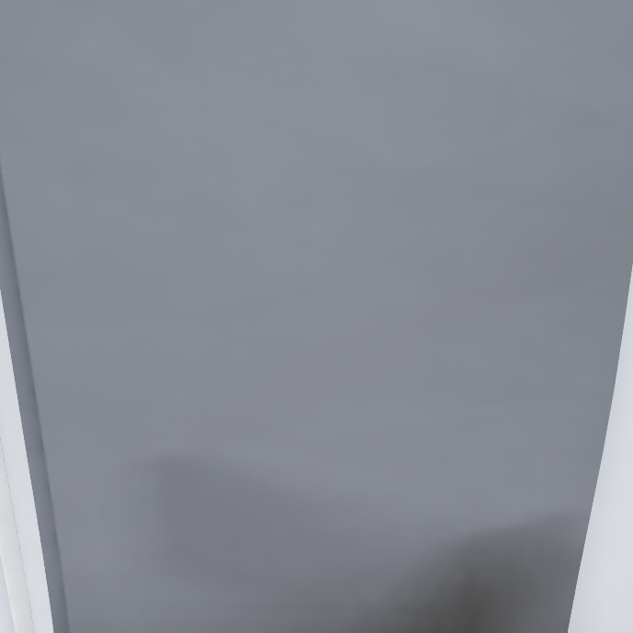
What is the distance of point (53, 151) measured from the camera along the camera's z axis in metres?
0.100

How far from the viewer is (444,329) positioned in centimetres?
10.9

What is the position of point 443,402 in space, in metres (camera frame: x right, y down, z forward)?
(0.018, 0.012, 0.113)

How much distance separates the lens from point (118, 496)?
11.9cm

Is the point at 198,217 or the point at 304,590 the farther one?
the point at 304,590

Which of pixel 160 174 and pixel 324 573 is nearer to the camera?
pixel 160 174

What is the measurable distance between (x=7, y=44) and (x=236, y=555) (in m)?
0.079

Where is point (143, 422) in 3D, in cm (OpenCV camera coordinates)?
(-2.5, 1.5, 11.4)

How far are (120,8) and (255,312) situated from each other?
0.041 m

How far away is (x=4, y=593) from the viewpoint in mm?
157

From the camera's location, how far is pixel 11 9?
93mm

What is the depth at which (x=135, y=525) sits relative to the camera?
0.121 m

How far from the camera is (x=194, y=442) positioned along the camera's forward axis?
0.379 feet

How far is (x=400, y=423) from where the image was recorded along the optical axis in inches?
4.51

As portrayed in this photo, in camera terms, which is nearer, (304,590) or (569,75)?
(569,75)

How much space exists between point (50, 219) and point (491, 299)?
0.060m

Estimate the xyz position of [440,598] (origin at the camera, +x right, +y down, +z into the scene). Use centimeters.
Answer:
(2.0, 4.5, 12.7)

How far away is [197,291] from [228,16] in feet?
0.116

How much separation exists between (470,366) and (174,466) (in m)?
0.046

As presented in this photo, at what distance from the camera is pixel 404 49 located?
0.312 ft
